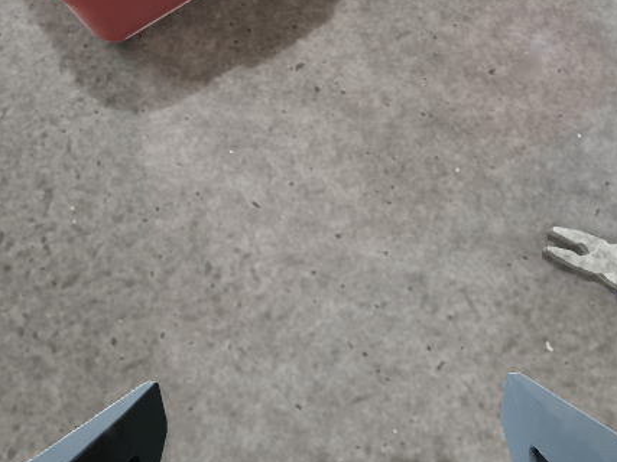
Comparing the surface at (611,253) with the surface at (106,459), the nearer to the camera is the surface at (106,459).
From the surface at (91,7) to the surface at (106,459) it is 0.39m.
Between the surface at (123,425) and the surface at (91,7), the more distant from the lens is the surface at (91,7).
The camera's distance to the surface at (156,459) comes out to 0.10m.
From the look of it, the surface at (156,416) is 0.11m from the camera.
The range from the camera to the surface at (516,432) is 0.10m.
